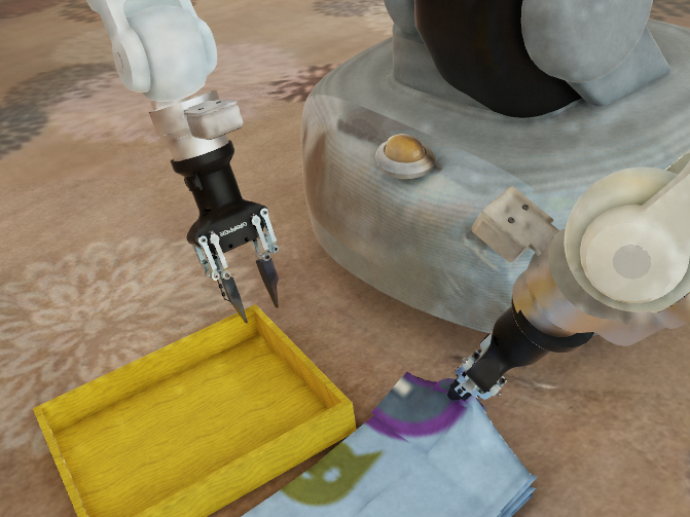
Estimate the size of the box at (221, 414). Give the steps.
Real span ≈ 28.8 cm
Edge pixels: (67, 492), (317, 367)
Span in pixels = √((317 - 67)² + (492 - 367)²) = 280 px
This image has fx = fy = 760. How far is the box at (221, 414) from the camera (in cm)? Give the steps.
Depth = focal length × real span / span in pixels = 760 × 28.8 / 280 = 78.2 cm
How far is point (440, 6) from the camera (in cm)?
76.4
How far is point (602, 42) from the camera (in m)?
0.71
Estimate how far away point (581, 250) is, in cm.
48.9
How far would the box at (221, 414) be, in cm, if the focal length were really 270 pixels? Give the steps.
Depth = focal length × real span / span in pixels = 270 × 28.8 / 280 = 27.8 cm
